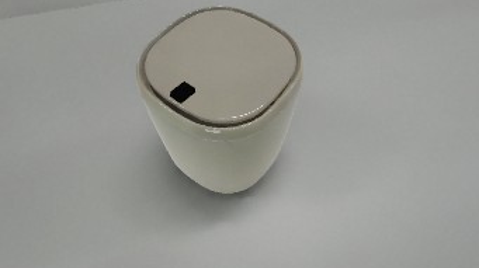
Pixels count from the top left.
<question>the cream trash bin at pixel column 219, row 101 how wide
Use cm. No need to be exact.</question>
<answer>The width across the cream trash bin at pixel column 219, row 101 works out to 14 cm.</answer>
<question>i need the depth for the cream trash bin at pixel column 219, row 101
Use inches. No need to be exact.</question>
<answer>The distance between the lens and the cream trash bin at pixel column 219, row 101 is 9 in.</answer>
